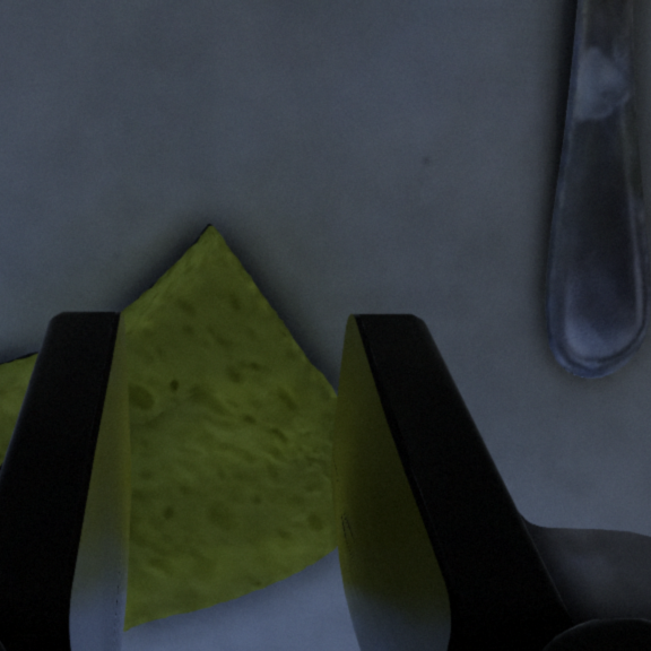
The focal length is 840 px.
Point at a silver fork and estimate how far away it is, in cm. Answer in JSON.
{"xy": [587, 234], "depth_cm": 18.5}
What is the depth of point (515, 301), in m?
0.194
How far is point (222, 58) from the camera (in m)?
0.171
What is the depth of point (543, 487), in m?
0.212
